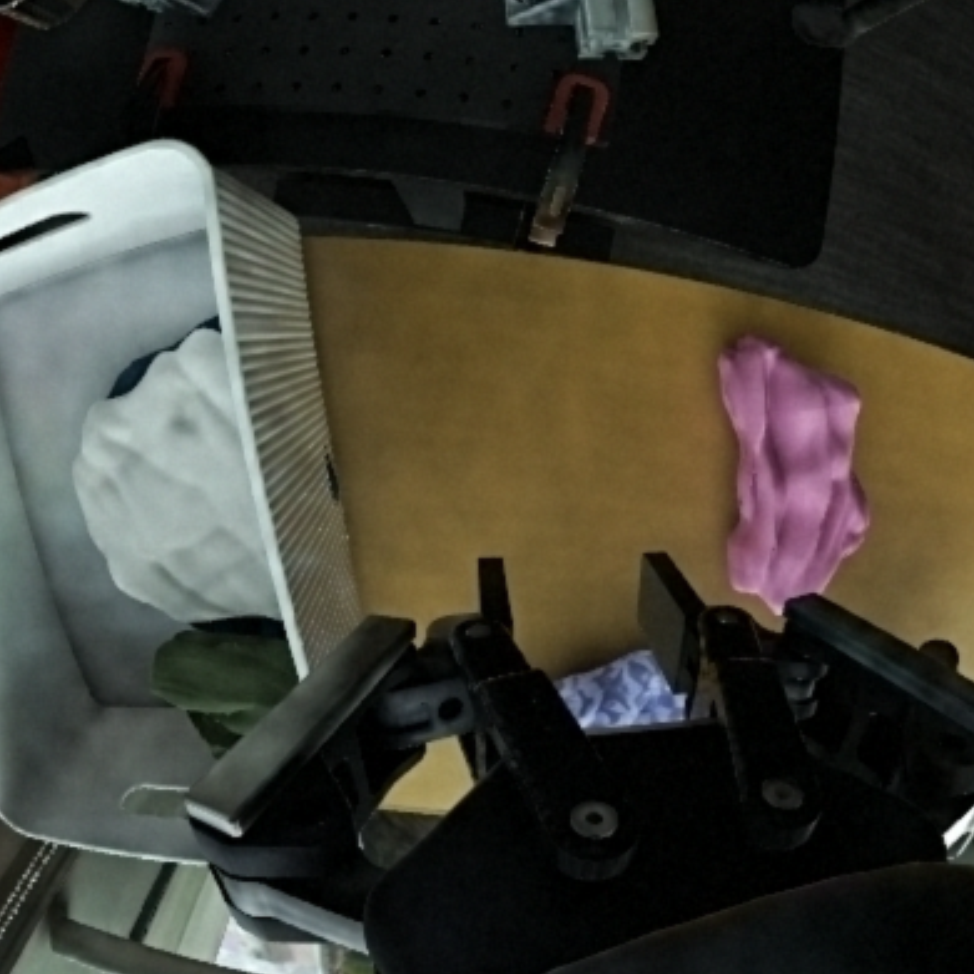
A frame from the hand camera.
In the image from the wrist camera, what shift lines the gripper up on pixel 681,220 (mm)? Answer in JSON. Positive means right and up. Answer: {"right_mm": 102, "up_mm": 135}
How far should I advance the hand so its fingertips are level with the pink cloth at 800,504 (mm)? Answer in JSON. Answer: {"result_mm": 167}
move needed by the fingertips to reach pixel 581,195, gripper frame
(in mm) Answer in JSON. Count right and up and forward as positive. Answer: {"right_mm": 39, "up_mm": 146, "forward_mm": 218}
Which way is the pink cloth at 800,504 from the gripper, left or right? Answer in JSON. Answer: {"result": "right"}
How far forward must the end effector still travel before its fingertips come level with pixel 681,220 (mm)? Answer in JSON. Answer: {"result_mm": 217}
